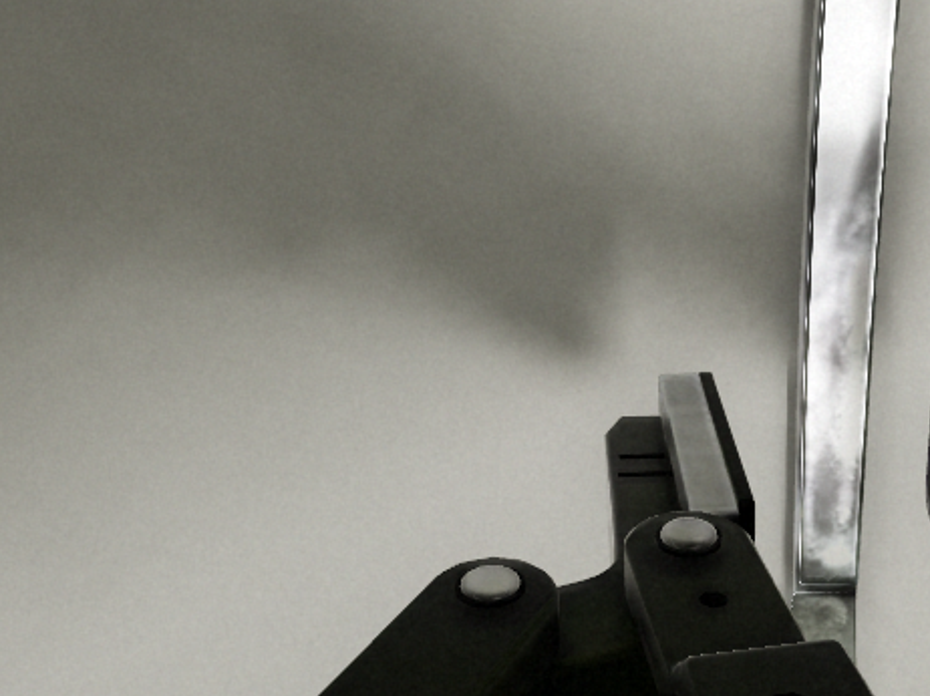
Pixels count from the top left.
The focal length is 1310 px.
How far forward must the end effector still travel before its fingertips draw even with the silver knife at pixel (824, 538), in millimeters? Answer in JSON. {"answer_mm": 26}
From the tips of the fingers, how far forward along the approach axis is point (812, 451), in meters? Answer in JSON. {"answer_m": 0.026}
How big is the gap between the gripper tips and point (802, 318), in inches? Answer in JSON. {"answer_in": 1.1}
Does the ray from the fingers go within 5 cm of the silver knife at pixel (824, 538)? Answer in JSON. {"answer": true}
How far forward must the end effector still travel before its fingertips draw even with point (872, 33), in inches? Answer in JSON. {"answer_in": 1.0}
